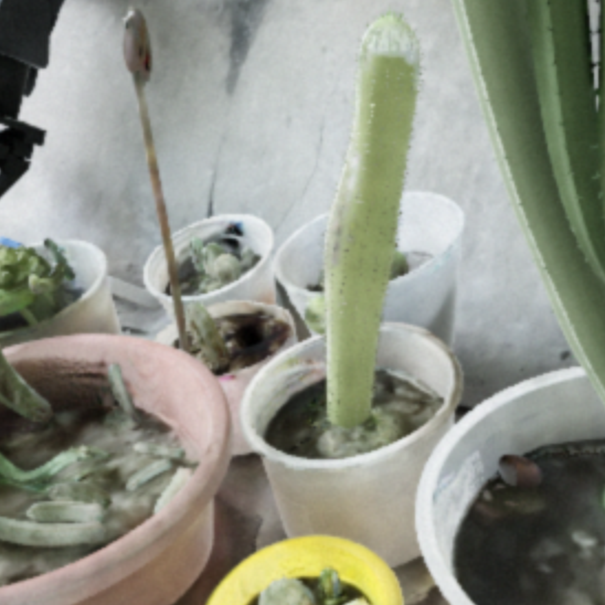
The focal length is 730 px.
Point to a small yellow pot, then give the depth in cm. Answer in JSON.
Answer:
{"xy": [308, 601], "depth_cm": 24.9}

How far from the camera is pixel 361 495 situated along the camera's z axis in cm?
30.6

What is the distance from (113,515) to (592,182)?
0.850 ft

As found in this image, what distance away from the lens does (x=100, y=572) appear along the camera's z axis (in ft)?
0.845

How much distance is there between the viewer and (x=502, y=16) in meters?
0.138

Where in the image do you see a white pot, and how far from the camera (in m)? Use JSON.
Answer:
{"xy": [314, 504], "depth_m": 0.316}

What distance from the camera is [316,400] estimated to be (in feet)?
1.201

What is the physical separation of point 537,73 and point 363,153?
0.446ft

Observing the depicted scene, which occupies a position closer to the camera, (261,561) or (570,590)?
(570,590)

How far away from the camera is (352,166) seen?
0.915ft

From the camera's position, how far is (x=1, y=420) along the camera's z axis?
407mm

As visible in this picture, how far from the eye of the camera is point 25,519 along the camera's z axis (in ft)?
1.076

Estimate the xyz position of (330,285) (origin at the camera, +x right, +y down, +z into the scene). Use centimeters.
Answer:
(1.2, -0.6, 30.4)

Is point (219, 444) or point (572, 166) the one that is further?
point (219, 444)

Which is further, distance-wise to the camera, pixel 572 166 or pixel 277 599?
pixel 277 599

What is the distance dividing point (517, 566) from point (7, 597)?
0.573ft

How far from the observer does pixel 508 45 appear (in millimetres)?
140

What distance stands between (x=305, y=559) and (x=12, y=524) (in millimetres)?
129

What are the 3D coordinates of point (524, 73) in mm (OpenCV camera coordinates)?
(43, -43, 143)
